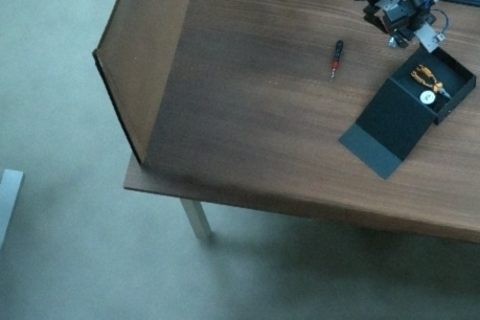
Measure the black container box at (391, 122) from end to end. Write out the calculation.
Real span ≈ 43.1 cm
Endpoints: (358, 158), (454, 58)
Span in pixels = √((454 - 358)² + (158 - 58)²) = 139 px
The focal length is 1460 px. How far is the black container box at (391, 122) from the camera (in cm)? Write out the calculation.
Depth = focal length · real span / span in pixels = 1460 · 43.1 / 139 = 452.7 cm
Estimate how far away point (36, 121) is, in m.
5.388
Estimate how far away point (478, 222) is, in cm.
434.0
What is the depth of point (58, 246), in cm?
517.0
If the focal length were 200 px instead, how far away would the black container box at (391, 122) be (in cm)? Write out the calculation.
Depth = focal length · real span / span in pixels = 200 · 43.1 / 139 = 62.0 cm
